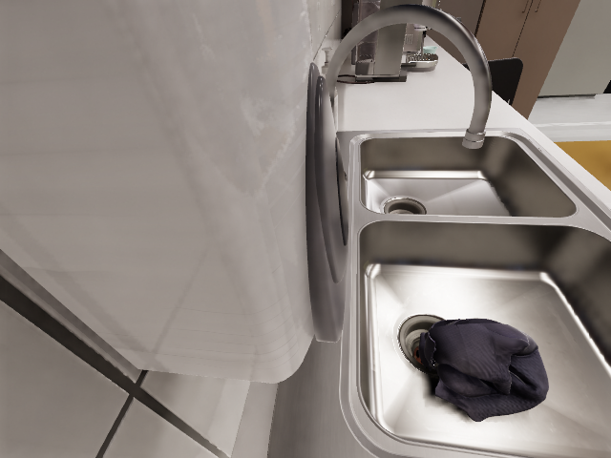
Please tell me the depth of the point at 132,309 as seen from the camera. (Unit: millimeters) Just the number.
106

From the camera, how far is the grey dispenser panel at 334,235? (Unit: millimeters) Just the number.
118

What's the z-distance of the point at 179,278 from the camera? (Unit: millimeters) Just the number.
88

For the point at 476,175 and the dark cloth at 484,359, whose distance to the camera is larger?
point at 476,175

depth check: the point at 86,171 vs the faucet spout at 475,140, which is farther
faucet spout at 475,140

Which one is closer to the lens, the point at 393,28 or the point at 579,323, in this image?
point at 579,323

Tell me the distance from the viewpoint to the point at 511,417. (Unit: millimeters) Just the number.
397

